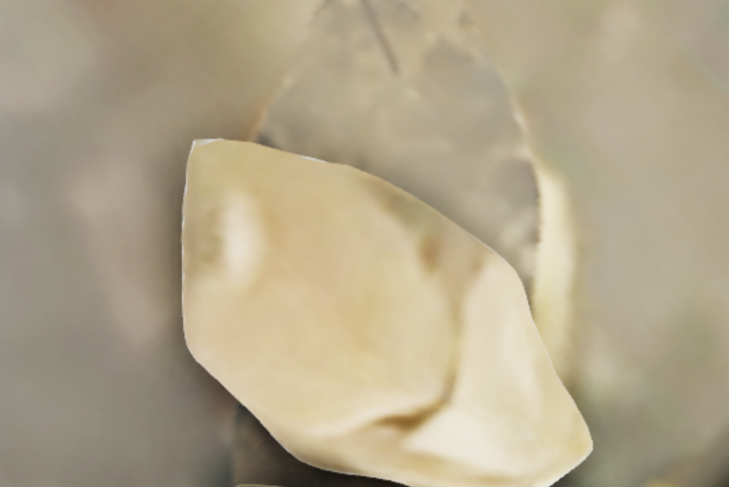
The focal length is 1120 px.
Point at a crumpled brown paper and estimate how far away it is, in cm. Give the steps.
Position in the image: (415, 390)
Edge pixels: (182, 280), (554, 370)
Span in pixels = sqrt((554 - 182)^2 + (370 - 280)^2) = 383 px
Physical span ≈ 6.1 cm
Depth = focal length * physical span / span in pixels = 1120 * 6.1 / 383 = 17.8 cm
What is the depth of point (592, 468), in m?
0.184
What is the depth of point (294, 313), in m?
0.172
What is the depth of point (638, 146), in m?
0.202
